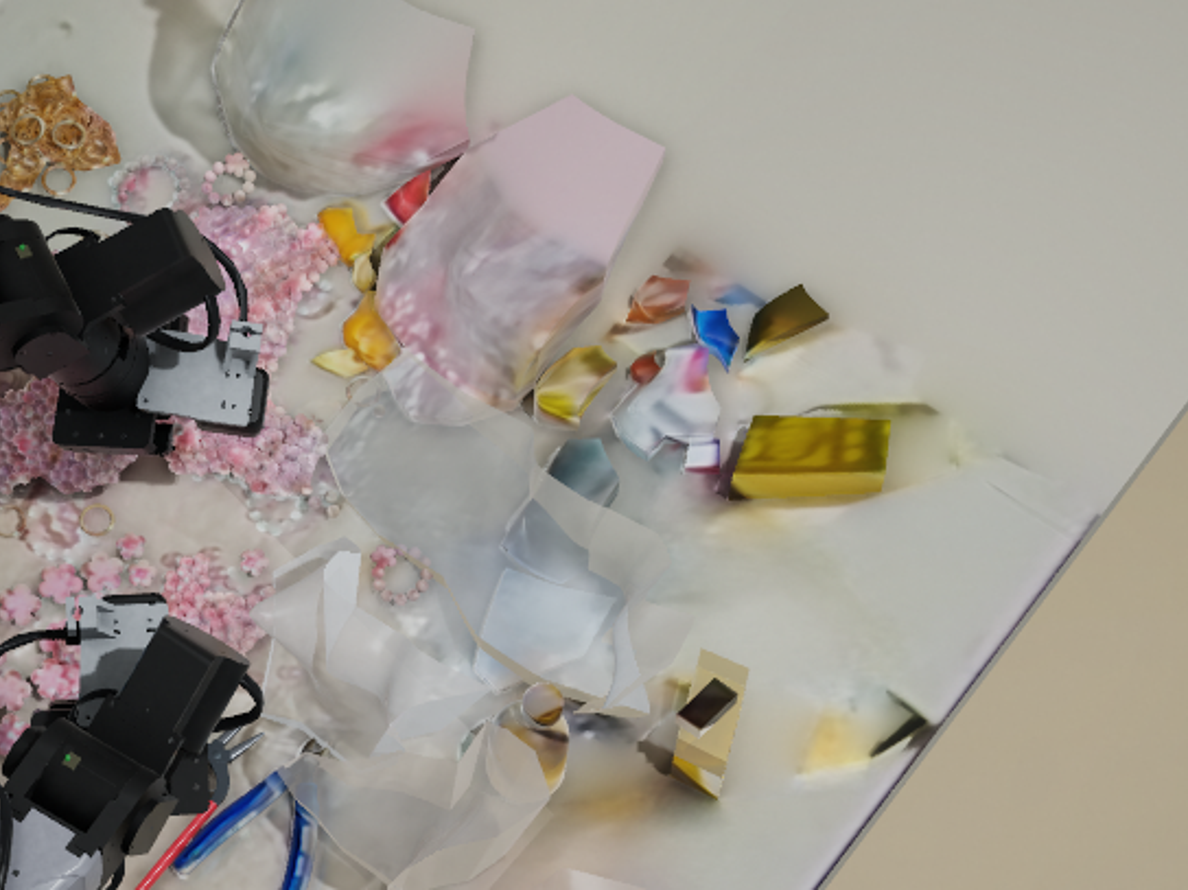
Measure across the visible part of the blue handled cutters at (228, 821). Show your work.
True span ≈ 8.7 cm
Edge pixels: (175, 867), (280, 778)
Apparent span = √((280 - 175)² + (867 - 778)²) = 138 px
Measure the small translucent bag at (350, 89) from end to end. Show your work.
True span ≈ 17.5 cm
Edge pixels: (239, 11), (450, 159)
Apparent span = √((450 - 239)² + (159 - 11)²) = 258 px
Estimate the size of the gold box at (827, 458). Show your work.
True span ≈ 9.6 cm
Edge pixels: (739, 458), (886, 458)
Apparent span = 886 - 739 = 147 px
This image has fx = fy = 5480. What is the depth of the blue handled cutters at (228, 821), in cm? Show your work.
Depth = focal length · true span / apparent span = 5480 · 8.7 / 138 = 345.5 cm
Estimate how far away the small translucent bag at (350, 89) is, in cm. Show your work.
Depth = focal length · true span / apparent span = 5480 · 17.5 / 258 = 371.7 cm
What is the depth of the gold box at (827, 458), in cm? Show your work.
Depth = focal length · true span / apparent span = 5480 · 9.6 / 147 = 357.9 cm
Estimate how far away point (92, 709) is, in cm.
317.7
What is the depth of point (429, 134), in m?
3.62
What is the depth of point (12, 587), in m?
3.49
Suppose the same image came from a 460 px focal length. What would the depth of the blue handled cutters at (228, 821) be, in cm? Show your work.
Depth = focal length · true span / apparent span = 460 · 8.7 / 138 = 29.0 cm
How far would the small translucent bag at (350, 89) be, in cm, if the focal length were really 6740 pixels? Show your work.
Depth = focal length · true span / apparent span = 6740 · 17.5 / 258 = 457.2 cm
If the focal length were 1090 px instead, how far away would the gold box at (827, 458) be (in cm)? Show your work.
Depth = focal length · true span / apparent span = 1090 · 9.6 / 147 = 71.2 cm
